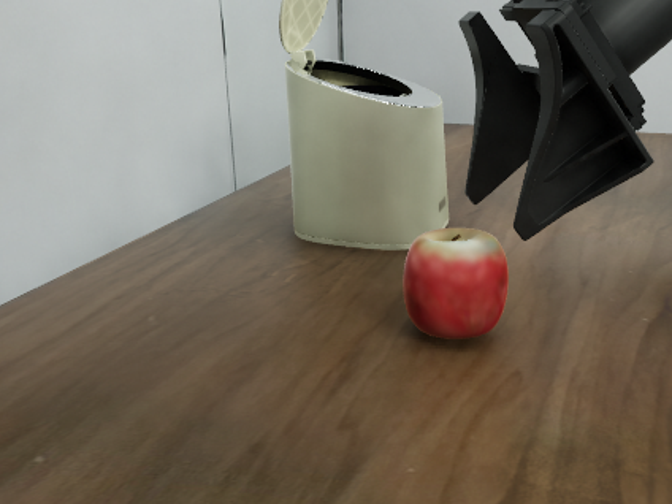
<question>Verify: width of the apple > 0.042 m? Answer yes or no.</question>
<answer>yes</answer>
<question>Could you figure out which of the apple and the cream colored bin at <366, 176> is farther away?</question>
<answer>Farther: the cream colored bin</answer>
